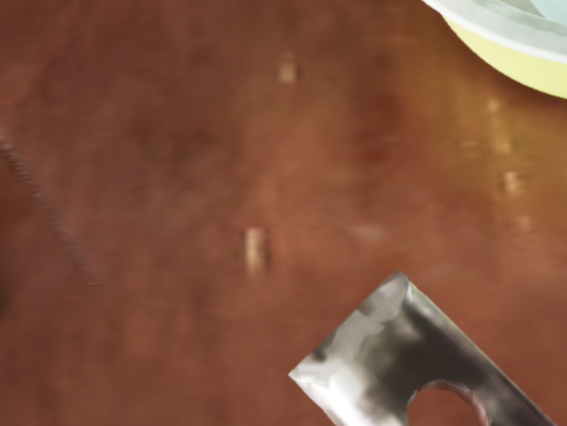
[INFO] range offset the spot at <355, 191> behind the silver pot near <367, 388>: 0.131 m
[INFO] the spot at <269, 268> → the silver pot near <367, 388> length: 0.129 m
[INFO] the spot at <537, 22> distance to camera: 0.238 m
